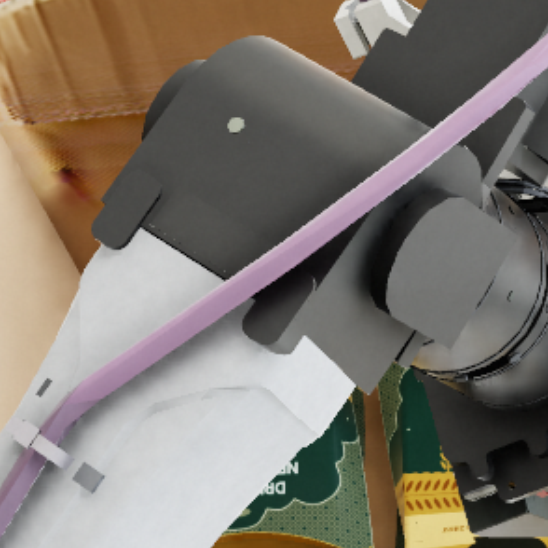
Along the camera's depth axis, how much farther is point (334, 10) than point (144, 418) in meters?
0.68
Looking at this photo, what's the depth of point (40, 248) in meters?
1.41
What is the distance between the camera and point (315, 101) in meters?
0.66
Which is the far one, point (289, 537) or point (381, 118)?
point (289, 537)
